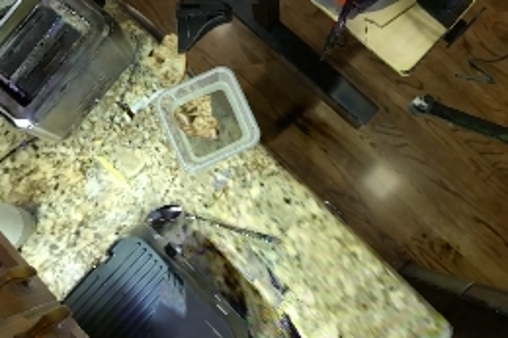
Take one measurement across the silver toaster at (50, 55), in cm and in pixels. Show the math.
Real size ≈ 24.4 cm
Opposite edges: (4, 17), (101, 97)
Apparent size = √((101 - 4)² + (97 - 17)²) = 126 px
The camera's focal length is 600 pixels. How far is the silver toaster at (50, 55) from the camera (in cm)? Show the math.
Depth = focal length × real size / apparent size = 600 × 24.4 / 126 = 116.2 cm
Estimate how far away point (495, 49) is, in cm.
204.0
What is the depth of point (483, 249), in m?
1.903
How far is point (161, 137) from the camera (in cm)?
120.3
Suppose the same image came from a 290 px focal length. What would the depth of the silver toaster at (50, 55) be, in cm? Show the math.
Depth = focal length × real size / apparent size = 290 × 24.4 / 126 = 56.2 cm
